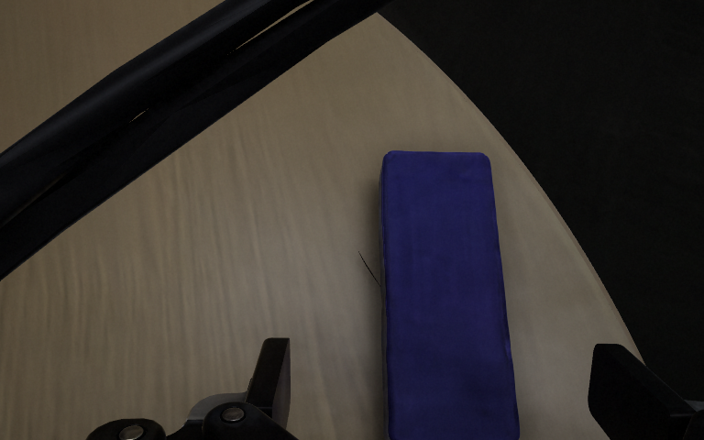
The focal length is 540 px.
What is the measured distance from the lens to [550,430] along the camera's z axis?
22.6cm

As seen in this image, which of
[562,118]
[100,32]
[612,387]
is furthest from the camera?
[562,118]

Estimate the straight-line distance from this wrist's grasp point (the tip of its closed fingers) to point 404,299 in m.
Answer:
0.050

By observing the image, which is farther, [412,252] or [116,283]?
[116,283]

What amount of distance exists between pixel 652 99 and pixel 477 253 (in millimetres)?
1137

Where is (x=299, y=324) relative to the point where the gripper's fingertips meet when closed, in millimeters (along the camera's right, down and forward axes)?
(-49, 7, 74)

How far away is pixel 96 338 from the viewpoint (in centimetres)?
23.7

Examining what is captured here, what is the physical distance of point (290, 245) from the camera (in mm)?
255

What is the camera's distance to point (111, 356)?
0.234m

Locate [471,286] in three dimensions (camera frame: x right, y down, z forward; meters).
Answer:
(0.049, 0.027, 0.219)

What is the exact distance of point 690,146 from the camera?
1.114 metres

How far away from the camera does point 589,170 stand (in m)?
1.086

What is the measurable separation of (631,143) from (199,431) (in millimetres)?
1191

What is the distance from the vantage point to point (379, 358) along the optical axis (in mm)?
236

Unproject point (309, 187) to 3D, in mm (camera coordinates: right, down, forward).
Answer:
(-21, -16, 267)

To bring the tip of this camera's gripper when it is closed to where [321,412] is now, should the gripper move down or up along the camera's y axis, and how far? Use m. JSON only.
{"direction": "down", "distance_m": 0.041}

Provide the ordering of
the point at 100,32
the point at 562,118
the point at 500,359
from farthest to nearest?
the point at 562,118, the point at 100,32, the point at 500,359

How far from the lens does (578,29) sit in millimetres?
1218

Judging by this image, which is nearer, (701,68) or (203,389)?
(203,389)

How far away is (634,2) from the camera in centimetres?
125.2

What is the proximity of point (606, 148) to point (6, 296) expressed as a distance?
1.115 meters

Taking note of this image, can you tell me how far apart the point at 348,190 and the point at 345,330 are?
7.0 cm

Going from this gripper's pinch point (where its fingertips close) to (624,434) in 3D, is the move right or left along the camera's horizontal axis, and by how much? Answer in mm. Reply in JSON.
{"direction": "right", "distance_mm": 43}

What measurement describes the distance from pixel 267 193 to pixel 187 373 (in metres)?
0.091

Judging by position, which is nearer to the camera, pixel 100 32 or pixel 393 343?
pixel 393 343

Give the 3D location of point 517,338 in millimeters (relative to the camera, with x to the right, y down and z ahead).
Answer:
(74, 53, 241)

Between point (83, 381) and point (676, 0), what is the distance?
1471 mm
